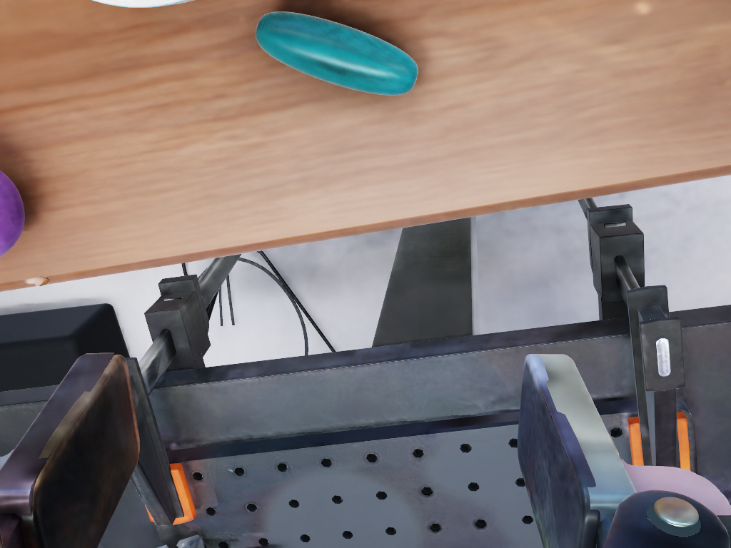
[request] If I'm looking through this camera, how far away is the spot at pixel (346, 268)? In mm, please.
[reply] 1180
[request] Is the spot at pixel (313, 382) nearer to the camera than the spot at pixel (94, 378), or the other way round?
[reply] spot at pixel (94, 378)
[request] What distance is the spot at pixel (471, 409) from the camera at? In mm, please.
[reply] 384
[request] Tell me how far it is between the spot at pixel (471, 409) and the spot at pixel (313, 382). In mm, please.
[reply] 86
